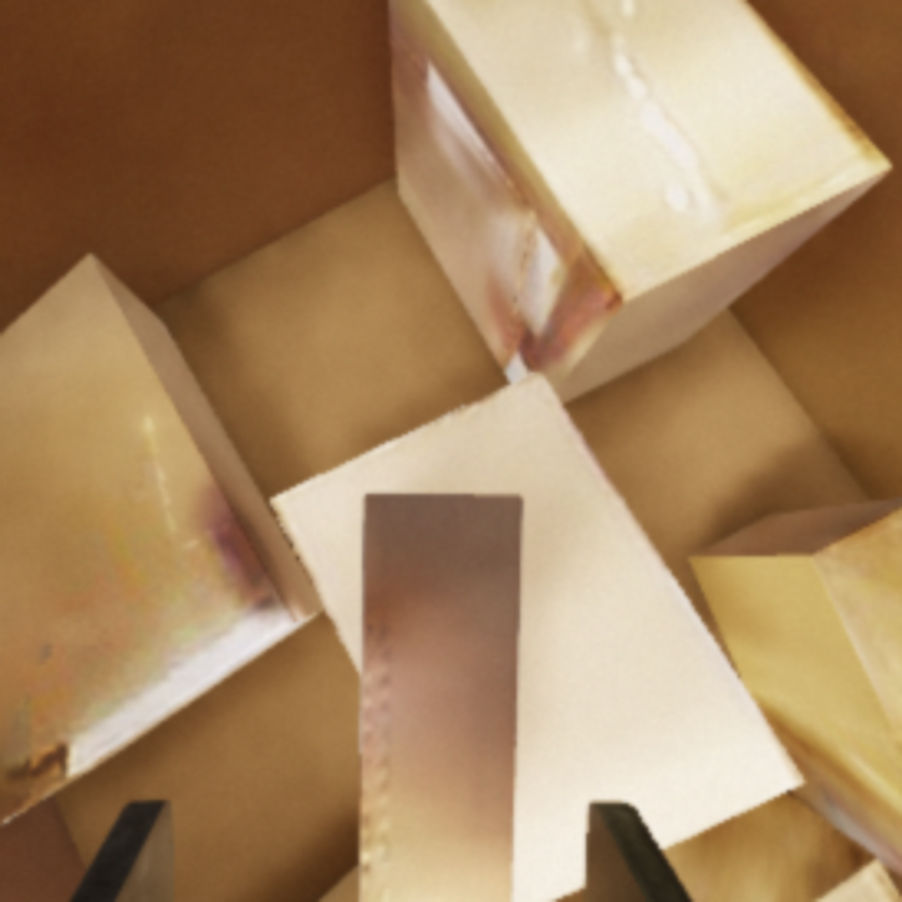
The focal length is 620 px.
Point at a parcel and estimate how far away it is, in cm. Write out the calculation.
Pixel: (455, 857)
Edge pixels: (362, 714), (516, 716)
Span in pixels = sqrt((516 - 362)^2 + (716 - 714)^2) = 154 px
Real span: about 4.4 cm
Distance from the camera = focal length * real span / span in pixels = 620 * 4.4 / 154 = 17.7 cm
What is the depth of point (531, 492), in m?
0.280
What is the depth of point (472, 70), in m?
0.265
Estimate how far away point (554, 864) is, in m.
0.253
